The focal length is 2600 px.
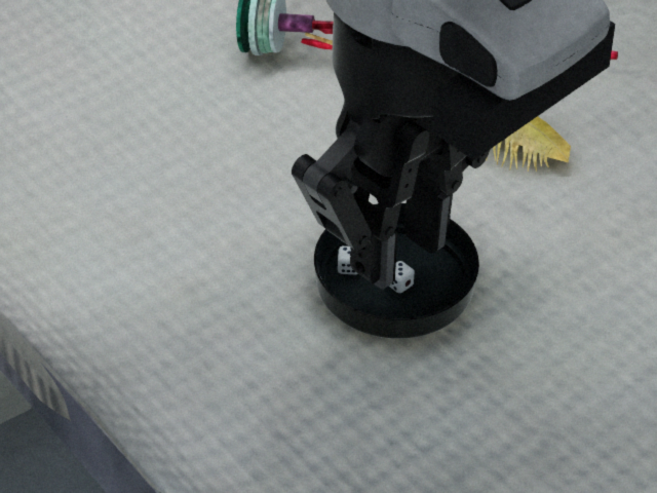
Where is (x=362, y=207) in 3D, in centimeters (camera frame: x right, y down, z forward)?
(1.6, -1.8, 123.8)

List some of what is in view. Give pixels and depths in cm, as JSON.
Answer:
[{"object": "feather shuttlecock", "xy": [254, 20], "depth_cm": 140.1}]

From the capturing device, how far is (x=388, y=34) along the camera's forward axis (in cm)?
113.0

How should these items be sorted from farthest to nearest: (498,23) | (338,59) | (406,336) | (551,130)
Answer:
(551,130)
(406,336)
(338,59)
(498,23)

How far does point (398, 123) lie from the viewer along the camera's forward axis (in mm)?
1194

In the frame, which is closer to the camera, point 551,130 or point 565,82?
point 565,82

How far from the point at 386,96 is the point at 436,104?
0.05m

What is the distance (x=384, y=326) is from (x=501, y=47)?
21.5 cm

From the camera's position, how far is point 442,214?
1272mm

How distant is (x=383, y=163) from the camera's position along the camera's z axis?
1.20 metres

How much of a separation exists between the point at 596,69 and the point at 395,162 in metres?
0.11

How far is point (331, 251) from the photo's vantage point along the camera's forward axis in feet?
4.30

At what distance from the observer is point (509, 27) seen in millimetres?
1103

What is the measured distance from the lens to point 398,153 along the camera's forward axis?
1.20m

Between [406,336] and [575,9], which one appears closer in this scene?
[575,9]

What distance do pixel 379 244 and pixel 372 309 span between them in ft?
0.17

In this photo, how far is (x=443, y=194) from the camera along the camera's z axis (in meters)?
1.27

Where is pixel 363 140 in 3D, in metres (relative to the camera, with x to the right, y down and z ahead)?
(0.016, -0.048, 1.184)
